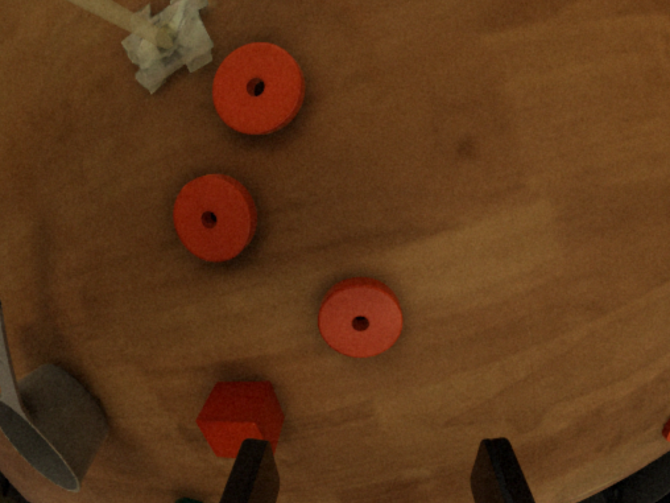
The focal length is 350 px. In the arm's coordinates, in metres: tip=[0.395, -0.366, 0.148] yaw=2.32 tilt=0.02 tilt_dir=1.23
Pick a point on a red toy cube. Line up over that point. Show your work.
Red toy cube: pixel (227, 419)
Going straight down, the gripper lands at: (371, 335)
Offset right in the picture ~ -0.067 m
Offset up in the picture ~ -0.039 m
Picture right, in the arm's axes = (cos(yaw), sin(yaw)) = (cos(2.32), sin(2.32)) = (-0.681, 0.732)
Picture up, in the arm's axes = (-sin(yaw), cos(yaw)) = (-0.732, -0.681)
Move = offset right * picture right + offset up * picture up = -0.067 * (-0.681, 0.732) + (-0.039) * (-0.732, -0.681) = (0.074, -0.022) m
Goal = tip + move = (0.395, -0.366) + (0.074, -0.022) = (0.469, -0.388) m
Length of the move = sqrt(0.074**2 + (-0.022)**2) = 0.077 m
Lined up before moving (within 0.02 m)? 0.077 >= 0.02, so no
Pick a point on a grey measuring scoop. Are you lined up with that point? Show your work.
Grey measuring scoop: pixel (23, 411)
Going straight down, the gripper lands at: (371, 335)
Offset right in the picture ~ -0.201 m
Offset up in the picture ~ -0.052 m
Picture right, in the arm's axes = (cos(yaw), sin(yaw)) = (cos(2.32), sin(2.32)) = (-0.681, 0.732)
Picture up, in the arm's axes = (-sin(yaw), cos(yaw)) = (-0.732, -0.681)
Move = offset right * picture right + offset up * picture up = -0.201 * (-0.681, 0.732) + (-0.052) * (-0.732, -0.681) = (0.175, -0.112) m
Goal = tip + move = (0.395, -0.366) + (0.175, -0.112) = (0.570, -0.478) m
Length of the move = sqrt(0.175**2 + (-0.112)**2) = 0.208 m
Lined up (within 0.02 m)? 0.208 >= 0.02, so no
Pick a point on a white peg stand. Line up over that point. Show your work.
White peg stand: pixel (180, 24)
Going straight down, the gripper lands at: (371, 335)
Offset right in the picture ~ -0.084 m
Offset up in the picture ~ 0.138 m
Picture right, in the arm's axes = (cos(yaw), sin(yaw)) = (cos(2.32), sin(2.32)) = (-0.681, 0.732)
Picture up, in the arm's axes = (-sin(yaw), cos(yaw)) = (-0.732, -0.681)
Move = offset right * picture right + offset up * picture up = -0.084 * (-0.681, 0.732) + 0.138 * (-0.732, -0.681) = (-0.044, -0.155) m
Goal = tip + move = (0.395, -0.366) + (-0.044, -0.155) = (0.351, -0.521) m
Length of the move = sqrt((-0.044)**2 + (-0.155)**2) = 0.161 m
Lined up before moving (within 0.02 m)? 0.161 >= 0.02, so no
